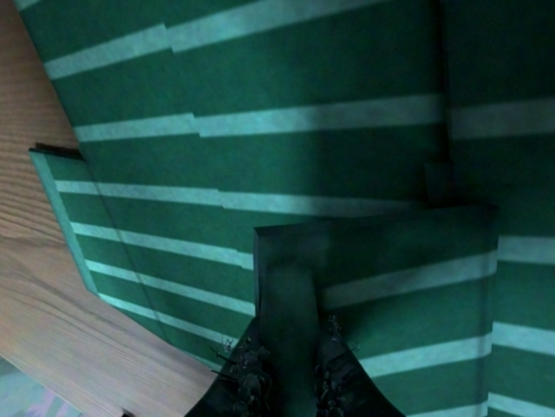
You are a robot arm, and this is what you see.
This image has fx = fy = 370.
> What's the distance from my viewpoint to the spot at [84, 231]? Roughly is fine.
20 centimetres
> Where along the depth axis is the spot at [456, 229], counting from the camera? Roughly is fine.
8 centimetres
> Judge whether the spot at [511, 218] lies more than 3.3 centimetres away from the camera. Answer yes or no.
yes
> Is it the spot at [253, 86] or the spot at [215, 194] that's farther from the camera?
the spot at [215, 194]
> How far does the camera sit from the spot at [16, 78]? Roughly is fine.
17 centimetres
> From where this photo was taken, how far away is the spot at [336, 119]? Roughly is fine.
9 centimetres
> Kindly provide the distance between the spot at [16, 78] and the spot at [253, 86]. Roughly is fine.
14 centimetres
